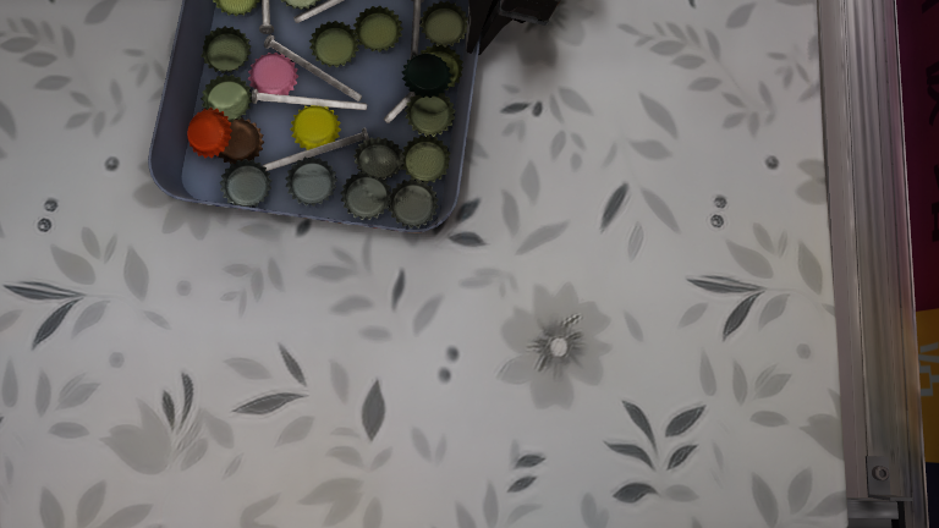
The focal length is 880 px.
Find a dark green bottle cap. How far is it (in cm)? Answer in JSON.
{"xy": [426, 71], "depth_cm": 56.2}
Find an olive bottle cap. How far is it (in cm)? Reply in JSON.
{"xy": [229, 55], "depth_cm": 57.3}
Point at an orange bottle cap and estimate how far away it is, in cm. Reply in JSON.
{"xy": [207, 132], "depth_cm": 55.1}
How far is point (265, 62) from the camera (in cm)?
56.8
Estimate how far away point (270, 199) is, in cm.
55.8
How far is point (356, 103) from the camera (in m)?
0.567
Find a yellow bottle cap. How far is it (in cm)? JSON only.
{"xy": [307, 130], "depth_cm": 56.1}
